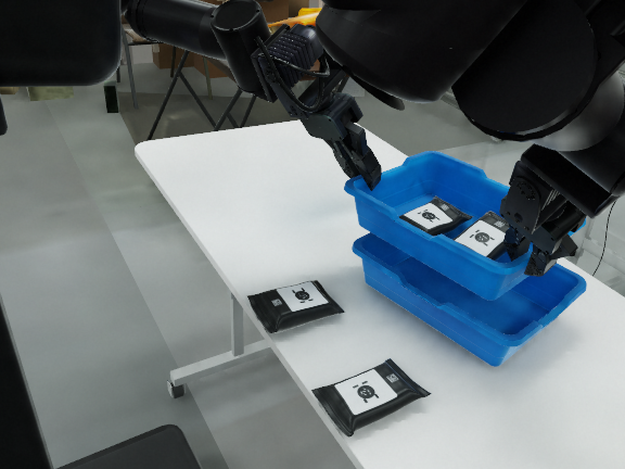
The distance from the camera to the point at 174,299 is 2.12 m.
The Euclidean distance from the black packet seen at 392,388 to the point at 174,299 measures 1.49 m.
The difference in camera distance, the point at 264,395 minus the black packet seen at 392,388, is 1.00 m.
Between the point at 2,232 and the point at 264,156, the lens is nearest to the point at 264,156.
